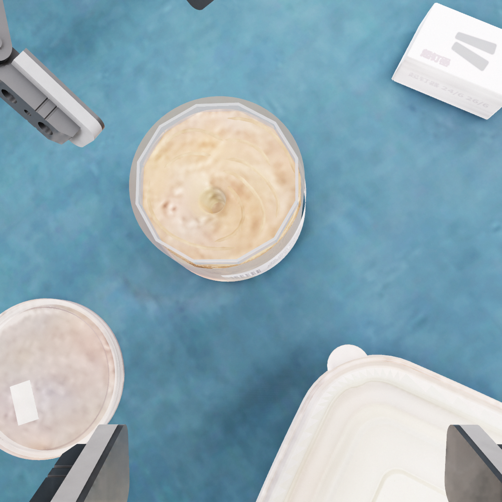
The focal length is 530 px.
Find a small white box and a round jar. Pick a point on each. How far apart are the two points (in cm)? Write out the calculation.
Small white box: at (432, 58), depth ~ 27.4 cm
Round jar: at (155, 138), depth ~ 25.4 cm
Difference in the image plane ~ 14.8 cm
Depth difference = 27.4 - 25.4 = 2.0 cm
Total distance = sqrt(difference in the image plane**2 + depth difference**2) = sqrt(14.8**2 + 2.0**2) = 14.9 cm
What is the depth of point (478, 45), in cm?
27.3
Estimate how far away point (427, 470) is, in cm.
20.9
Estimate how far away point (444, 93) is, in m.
0.29
